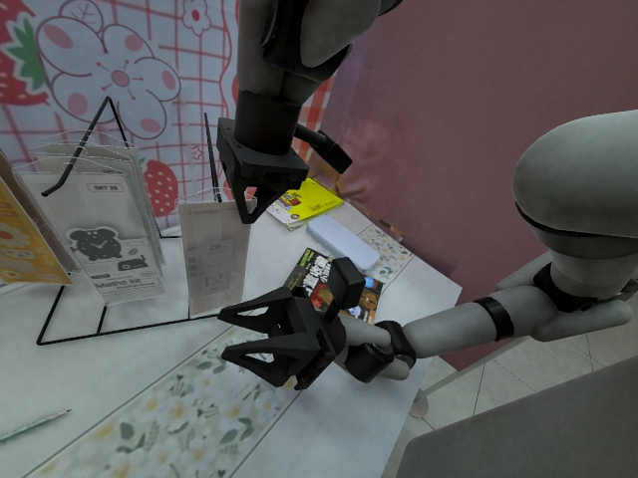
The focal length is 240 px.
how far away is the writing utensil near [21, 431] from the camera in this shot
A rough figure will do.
28 centimetres

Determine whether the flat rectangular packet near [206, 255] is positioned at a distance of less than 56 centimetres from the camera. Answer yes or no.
Yes

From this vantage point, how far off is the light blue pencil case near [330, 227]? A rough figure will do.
66 centimetres

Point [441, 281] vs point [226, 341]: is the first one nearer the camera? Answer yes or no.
No

